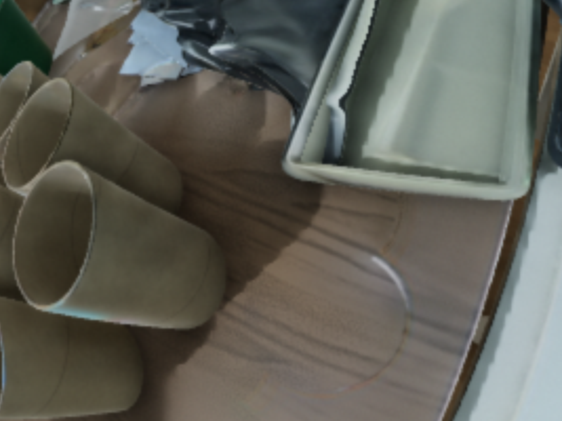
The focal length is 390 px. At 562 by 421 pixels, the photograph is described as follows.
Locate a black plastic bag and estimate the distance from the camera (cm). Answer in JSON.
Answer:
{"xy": [287, 26], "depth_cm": 19.1}

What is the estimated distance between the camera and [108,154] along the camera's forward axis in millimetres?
185

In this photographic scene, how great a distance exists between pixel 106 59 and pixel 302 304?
290 mm

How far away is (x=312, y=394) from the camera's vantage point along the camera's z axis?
0.181 metres

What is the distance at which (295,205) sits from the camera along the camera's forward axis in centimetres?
21.3

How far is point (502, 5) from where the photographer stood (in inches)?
7.58

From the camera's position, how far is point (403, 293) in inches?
7.00

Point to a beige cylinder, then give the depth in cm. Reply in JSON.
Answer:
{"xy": [7, 354], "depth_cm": 14.0}

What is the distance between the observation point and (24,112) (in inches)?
7.31

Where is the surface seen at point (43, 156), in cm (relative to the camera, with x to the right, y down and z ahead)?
(-14.4, -2.4, 20.5)

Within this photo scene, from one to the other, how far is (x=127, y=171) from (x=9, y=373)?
0.118 meters

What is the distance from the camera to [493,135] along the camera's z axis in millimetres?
176

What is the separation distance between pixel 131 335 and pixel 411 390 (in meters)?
0.166

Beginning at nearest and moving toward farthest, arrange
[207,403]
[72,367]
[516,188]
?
[516,188] < [72,367] < [207,403]

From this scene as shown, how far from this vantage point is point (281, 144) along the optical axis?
0.746ft

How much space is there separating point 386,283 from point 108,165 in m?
0.148

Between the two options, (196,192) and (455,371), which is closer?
(455,371)

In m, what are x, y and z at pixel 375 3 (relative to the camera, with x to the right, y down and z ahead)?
(0.049, -0.114, 0.188)

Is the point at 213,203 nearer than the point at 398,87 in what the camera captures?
No
